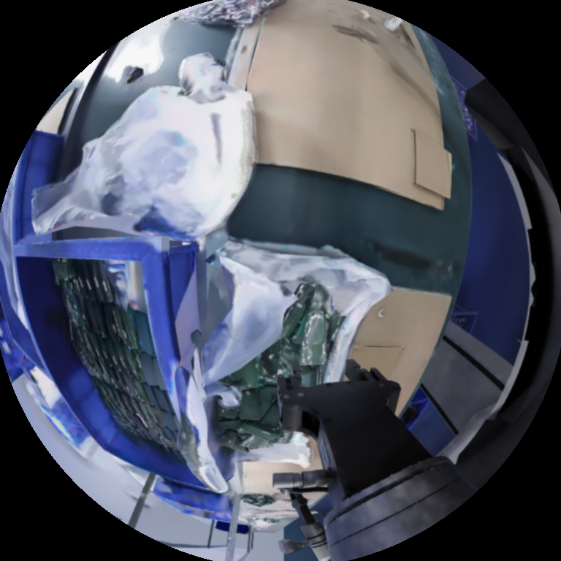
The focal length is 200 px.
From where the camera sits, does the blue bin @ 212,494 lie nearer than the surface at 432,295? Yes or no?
No.
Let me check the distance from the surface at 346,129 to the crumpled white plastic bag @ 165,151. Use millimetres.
Approx. 239 mm.
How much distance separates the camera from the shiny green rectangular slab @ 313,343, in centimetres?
Approx. 25.2 cm.
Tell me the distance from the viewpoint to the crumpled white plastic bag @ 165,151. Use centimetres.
Approx. 18.4 cm.
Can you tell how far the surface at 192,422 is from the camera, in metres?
Approx. 0.161 m.
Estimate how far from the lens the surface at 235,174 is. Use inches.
Approx. 7.9 in.
